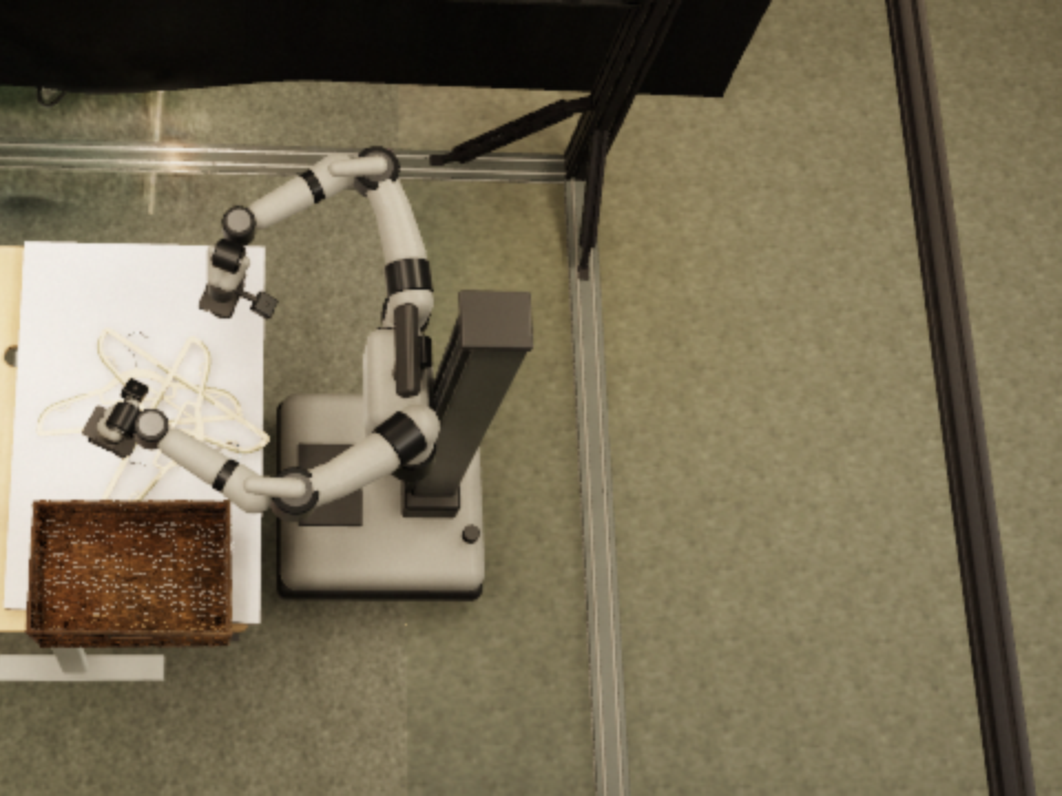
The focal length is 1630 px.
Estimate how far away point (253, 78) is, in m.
4.360
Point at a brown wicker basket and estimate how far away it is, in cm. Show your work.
Pixel: (209, 631)
Edges: (29, 573), (232, 573)
Apparent size = 232 - 29 = 203 px
Real size ~ 39.3 cm
Distance from the camera = focal length * real size / apparent size = 1630 * 39.3 / 203 = 315.6 cm
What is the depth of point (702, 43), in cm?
426.4
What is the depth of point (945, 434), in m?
2.071
